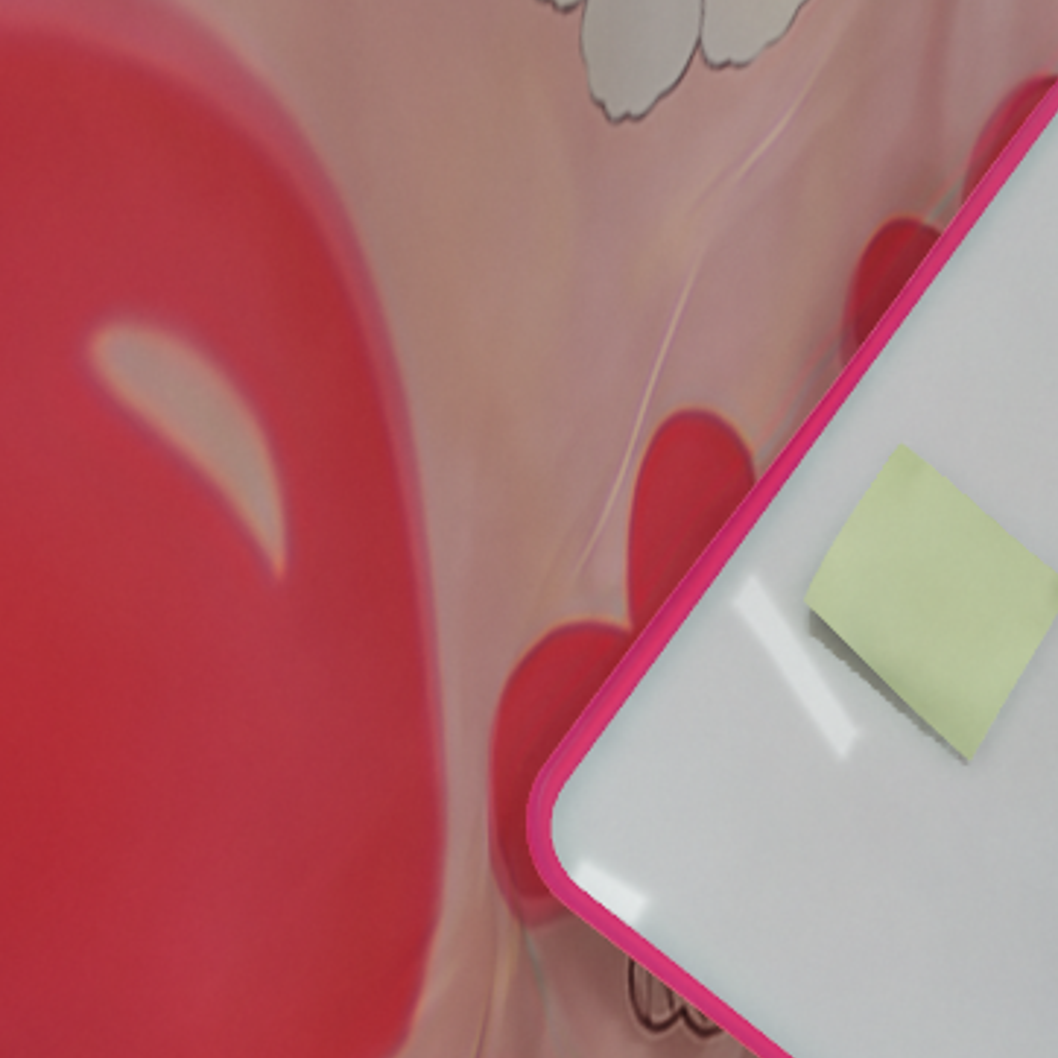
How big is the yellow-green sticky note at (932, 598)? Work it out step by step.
Real size ≈ 7.6 cm
Edge pixels: (844, 524), (1022, 673)
Size in pixels = √((1022 - 844)² + (673 - 524)²) = 232 px
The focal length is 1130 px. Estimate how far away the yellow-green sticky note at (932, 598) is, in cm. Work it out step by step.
Depth = focal length × real size / size in pixels = 1130 × 7.6 / 232 = 37.0 cm
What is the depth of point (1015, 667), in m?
0.364
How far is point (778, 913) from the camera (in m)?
0.334
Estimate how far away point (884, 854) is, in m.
0.345
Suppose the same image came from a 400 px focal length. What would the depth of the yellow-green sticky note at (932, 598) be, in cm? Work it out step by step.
Depth = focal length × real size / size in pixels = 400 × 7.6 / 232 = 13.1 cm
